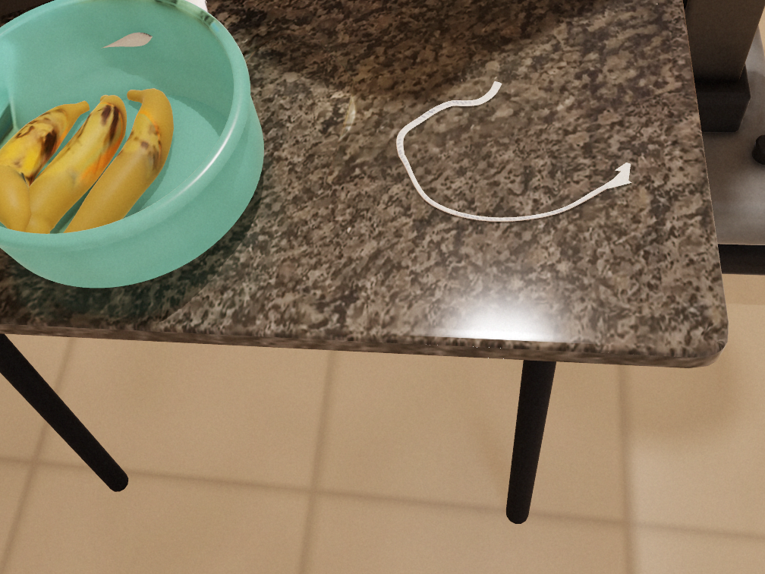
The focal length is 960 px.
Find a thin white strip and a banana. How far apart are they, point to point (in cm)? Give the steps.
Thin white strip: pixel (494, 89), depth: about 82.0 cm
Banana: pixel (83, 170), depth: about 79.3 cm
Offset in the image plane: about 35.2 cm
Depth offset = 82.0 - 79.3 = 2.7 cm
Straight-line distance = sqrt(offset in the image plane^2 + depth offset^2) = sqrt(35.2^2 + 2.7^2) = 35.3 cm
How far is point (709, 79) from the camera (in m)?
1.40
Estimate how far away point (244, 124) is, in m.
0.73
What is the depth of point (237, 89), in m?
0.74
